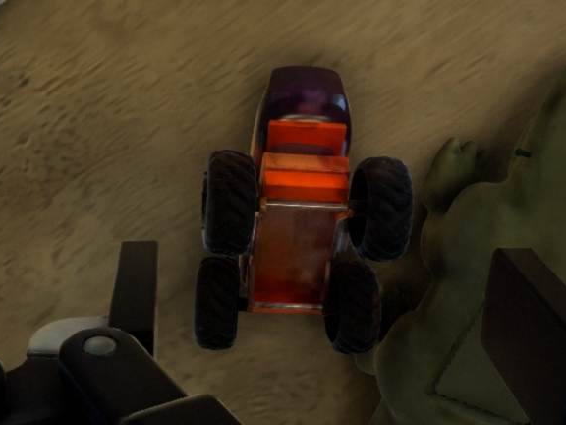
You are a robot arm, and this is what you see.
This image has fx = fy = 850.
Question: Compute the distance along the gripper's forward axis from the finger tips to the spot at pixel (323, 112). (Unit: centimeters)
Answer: 6.8 cm

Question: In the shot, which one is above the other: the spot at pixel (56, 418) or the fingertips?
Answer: the fingertips

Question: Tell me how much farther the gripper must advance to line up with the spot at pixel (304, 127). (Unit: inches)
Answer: 2.6 in

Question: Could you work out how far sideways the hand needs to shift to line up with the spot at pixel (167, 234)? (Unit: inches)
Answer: 1.2 in to the left

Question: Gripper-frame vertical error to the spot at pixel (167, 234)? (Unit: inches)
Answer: 1.3 in down

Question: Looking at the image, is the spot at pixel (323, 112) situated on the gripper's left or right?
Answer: right

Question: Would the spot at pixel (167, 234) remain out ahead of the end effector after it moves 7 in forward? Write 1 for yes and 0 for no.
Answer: 0

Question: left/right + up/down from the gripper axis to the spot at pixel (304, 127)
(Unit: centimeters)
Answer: 0.6 cm to the right, then 1.1 cm up

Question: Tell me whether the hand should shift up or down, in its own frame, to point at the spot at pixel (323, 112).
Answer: up

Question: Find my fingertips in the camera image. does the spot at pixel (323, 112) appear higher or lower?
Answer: higher

